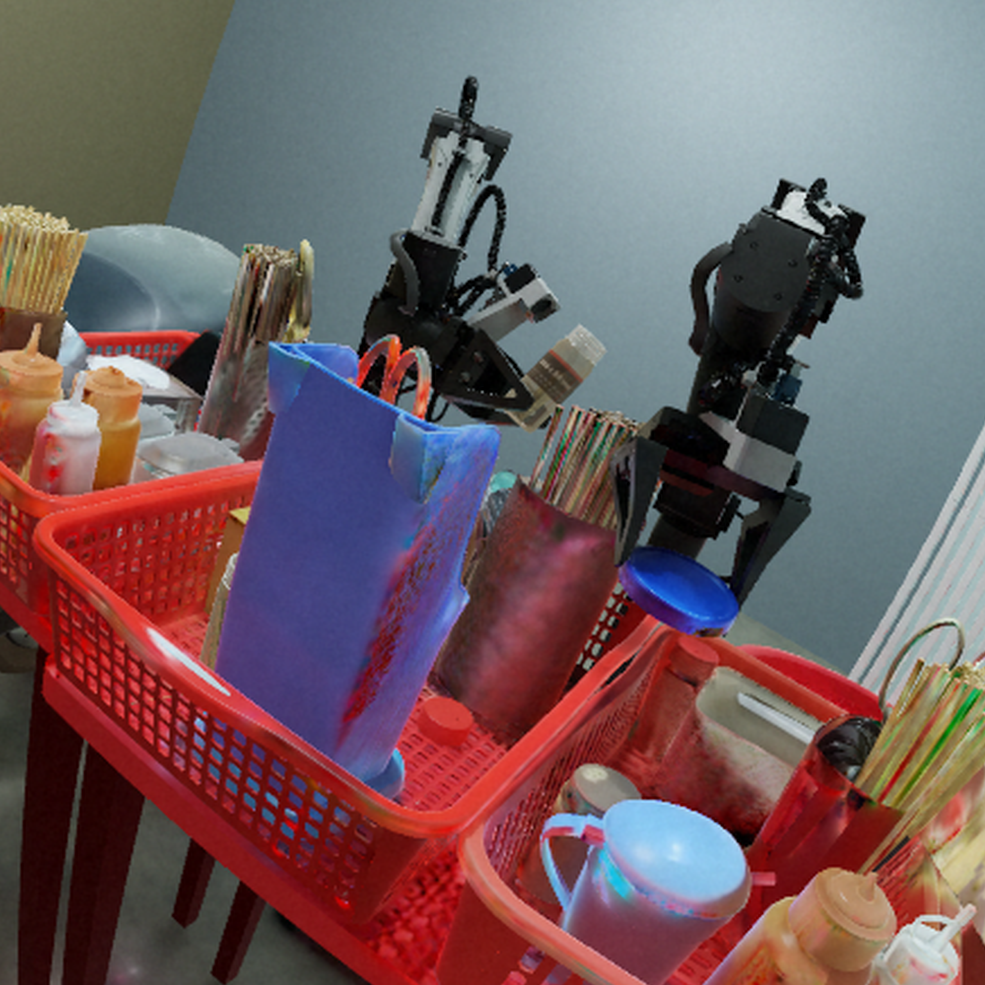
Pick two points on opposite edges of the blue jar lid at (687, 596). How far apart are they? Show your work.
True size ≈ 7.6 cm
Opposite edges: (626, 560), (731, 623)
Size in pixels = √((731 - 626)² + (623 - 560)²) = 122 px
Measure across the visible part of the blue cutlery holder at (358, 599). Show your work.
True size ≈ 13.4 cm
Opposite edges: (239, 545), (467, 593)
Size in pixels = √((467 - 239)² + (593 - 545)²) = 233 px
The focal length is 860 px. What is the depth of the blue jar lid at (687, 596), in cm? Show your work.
Distance from the camera = focal length · true size / size in pixels = 860 · 7.6 / 122 = 53.6 cm
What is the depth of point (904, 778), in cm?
46.2
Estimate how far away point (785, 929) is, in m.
0.354
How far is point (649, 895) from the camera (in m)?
0.414
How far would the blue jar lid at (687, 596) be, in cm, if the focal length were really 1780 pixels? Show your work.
Distance from the camera = focal length · true size / size in pixels = 1780 · 7.6 / 122 = 110.9 cm
